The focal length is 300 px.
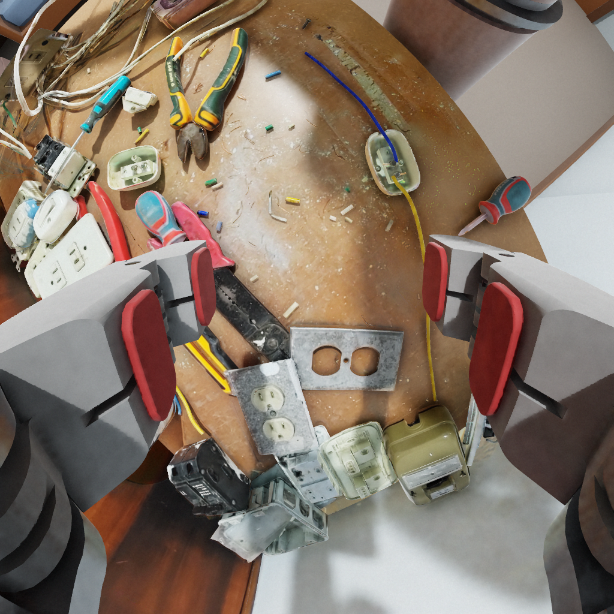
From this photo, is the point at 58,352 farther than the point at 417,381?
No

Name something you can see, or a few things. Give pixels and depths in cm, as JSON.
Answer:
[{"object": "teal screwdriver", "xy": [105, 102], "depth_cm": 22.4}, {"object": "gray outlet cover plate", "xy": [265, 406], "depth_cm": 29.8}, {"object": "gray metal cover plate", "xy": [347, 377], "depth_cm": 30.8}, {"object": "olive green meter cover", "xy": [419, 446], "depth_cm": 27.4}]

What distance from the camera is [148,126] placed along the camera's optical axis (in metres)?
0.255

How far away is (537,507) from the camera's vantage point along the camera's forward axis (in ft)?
0.683

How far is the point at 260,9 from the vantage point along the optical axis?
8.53 inches

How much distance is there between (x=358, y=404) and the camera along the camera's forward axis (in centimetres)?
32.2

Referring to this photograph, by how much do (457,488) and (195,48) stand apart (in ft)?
1.968

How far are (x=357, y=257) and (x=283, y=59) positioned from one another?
226mm

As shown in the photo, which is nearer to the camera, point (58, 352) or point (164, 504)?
point (58, 352)

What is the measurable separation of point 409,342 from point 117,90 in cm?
43.4

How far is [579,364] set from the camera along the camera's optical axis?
0.116 feet

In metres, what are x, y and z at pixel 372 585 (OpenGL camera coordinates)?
(0.083, -0.351, -0.255)

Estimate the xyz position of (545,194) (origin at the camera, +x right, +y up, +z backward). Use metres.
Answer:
(0.907, 0.427, -0.825)

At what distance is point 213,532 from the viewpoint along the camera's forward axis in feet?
1.221

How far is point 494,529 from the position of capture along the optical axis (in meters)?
0.226

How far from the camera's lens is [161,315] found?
0.237ft

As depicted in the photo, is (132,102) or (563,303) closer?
(563,303)

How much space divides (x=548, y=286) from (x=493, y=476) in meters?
0.379
